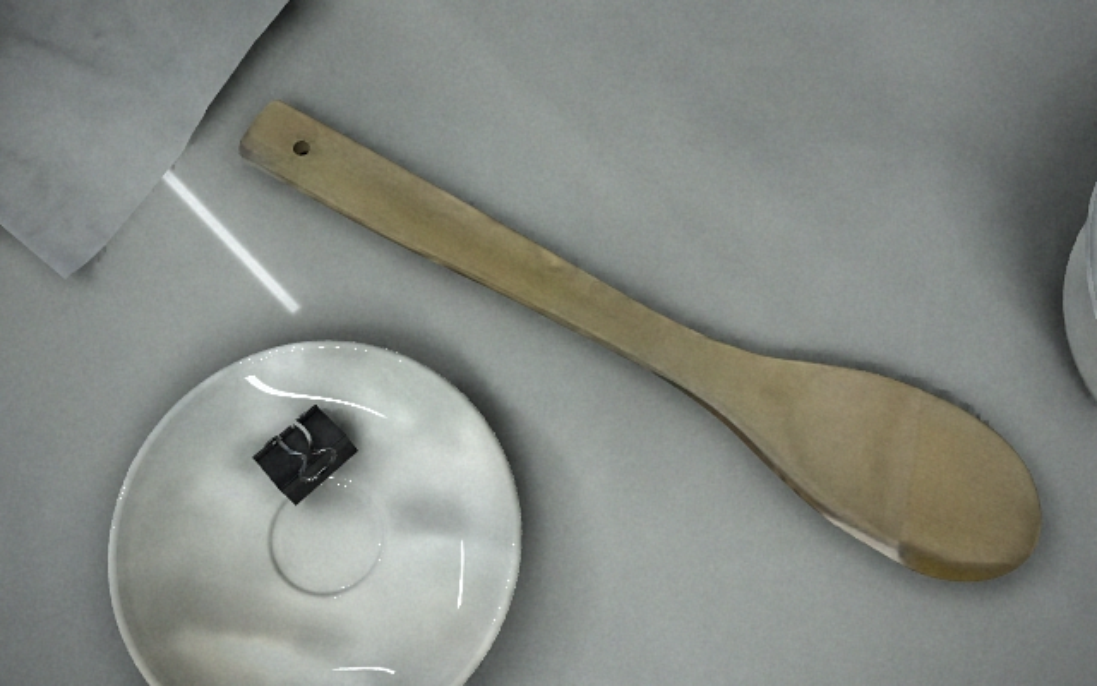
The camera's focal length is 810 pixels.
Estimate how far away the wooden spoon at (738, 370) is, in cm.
27.4
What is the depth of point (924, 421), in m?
0.280
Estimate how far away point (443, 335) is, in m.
0.281
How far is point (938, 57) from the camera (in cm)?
32.4
